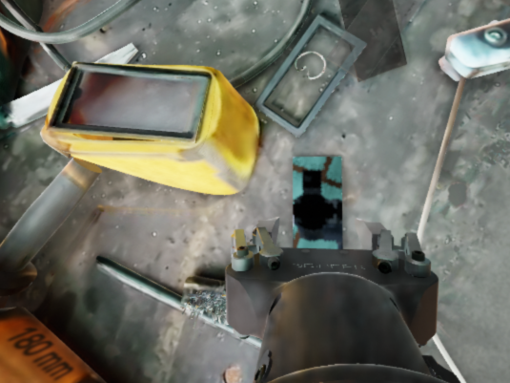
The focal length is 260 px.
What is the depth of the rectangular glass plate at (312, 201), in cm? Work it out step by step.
Actual span ≈ 5.1 cm
Edges: (292, 202), (342, 202)
Apparent span = 342 − 292 = 50 px
Distance = focal length × actual span ÷ apparent span = 260 × 5.1 ÷ 50 = 26.5 cm
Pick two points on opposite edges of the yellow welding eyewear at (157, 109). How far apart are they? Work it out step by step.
Actual span ≈ 10.9 cm
Edges: (139, 177), (169, 65)
Apparent span = √((169 − 139)² + (177 − 65)²) = 116 px
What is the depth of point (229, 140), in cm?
22.9
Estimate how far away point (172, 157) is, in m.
0.200
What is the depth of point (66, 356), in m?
0.253
